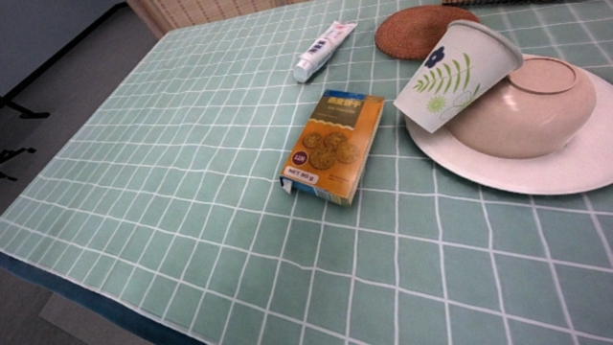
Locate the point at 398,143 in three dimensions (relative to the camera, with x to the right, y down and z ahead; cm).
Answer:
(11.9, -3.8, 24.1)

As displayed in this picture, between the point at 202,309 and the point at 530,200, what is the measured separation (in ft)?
1.144

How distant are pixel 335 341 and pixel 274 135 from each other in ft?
0.849

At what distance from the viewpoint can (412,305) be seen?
0.164 m

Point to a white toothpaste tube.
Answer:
(318, 52)

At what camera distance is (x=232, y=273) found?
0.211 meters

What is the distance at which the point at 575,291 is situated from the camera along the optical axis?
5.70 inches

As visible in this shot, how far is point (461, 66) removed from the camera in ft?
0.528

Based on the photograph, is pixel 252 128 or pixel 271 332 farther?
pixel 252 128

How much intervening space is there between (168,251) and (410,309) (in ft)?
0.934

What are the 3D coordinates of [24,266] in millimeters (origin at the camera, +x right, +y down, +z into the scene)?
(-450, 150, 298)

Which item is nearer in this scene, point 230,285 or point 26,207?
point 230,285

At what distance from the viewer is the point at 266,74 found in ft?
1.247

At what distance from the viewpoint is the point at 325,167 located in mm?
217

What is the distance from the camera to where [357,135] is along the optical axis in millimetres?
226

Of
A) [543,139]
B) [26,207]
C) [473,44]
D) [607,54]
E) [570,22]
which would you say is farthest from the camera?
[26,207]

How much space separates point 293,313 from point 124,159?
0.418 m

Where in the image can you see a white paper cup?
(443, 87)

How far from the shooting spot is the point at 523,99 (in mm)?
170
